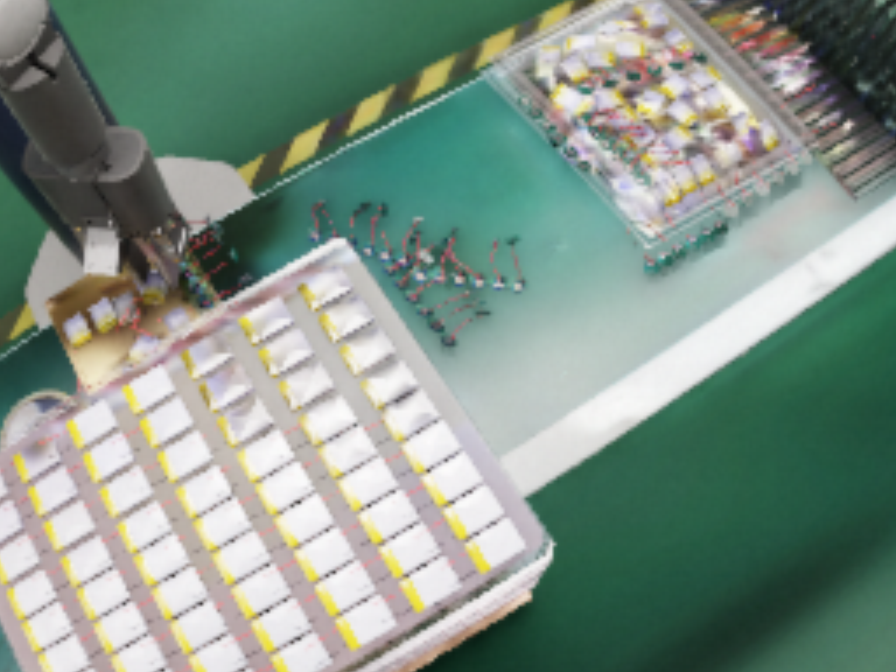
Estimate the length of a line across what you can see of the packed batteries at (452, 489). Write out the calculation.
Physical size: about 13.0 cm
Endpoints: (374, 372), (502, 563)
Apparent size = sqrt((502 - 374)^2 + (563 - 372)^2) = 230 px
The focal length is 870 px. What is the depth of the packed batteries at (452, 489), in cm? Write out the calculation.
Distance from the camera = focal length * physical size / apparent size = 870 * 13.0 / 230 = 49.2 cm
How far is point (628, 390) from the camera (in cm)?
75.2
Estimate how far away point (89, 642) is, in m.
0.472
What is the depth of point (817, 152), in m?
0.798
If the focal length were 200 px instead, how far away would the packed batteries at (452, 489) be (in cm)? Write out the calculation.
Distance from the camera = focal length * physical size / apparent size = 200 * 13.0 / 230 = 11.3 cm
